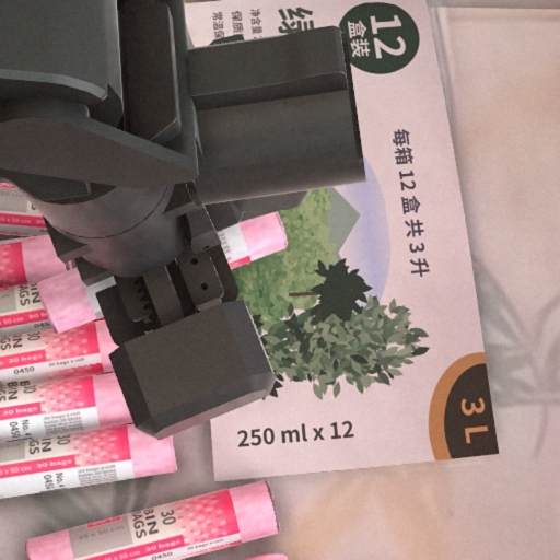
Query: Estimate the true distance between the surface at <416, 347> and the surface at <466, 301>. Report lengths in millimetres.
Result: 38
Query: Checking: how far is the surface at <155, 393> from my camera right now (millimetres)?
Result: 574
Query: Depth to the surface at <6, 98>, please. Report lengths in millimetres.
Result: 422
Query: Does the surface at <466, 301> lie beyond 440 millimetres of the camera?
Result: Yes
Query: From the camera, how far is the surface at <500, 28> (millimetres)?
Result: 822
Query: Estimate how far from the lens the surface at <416, 347> is. Report lengths in millimetres.
Result: 735
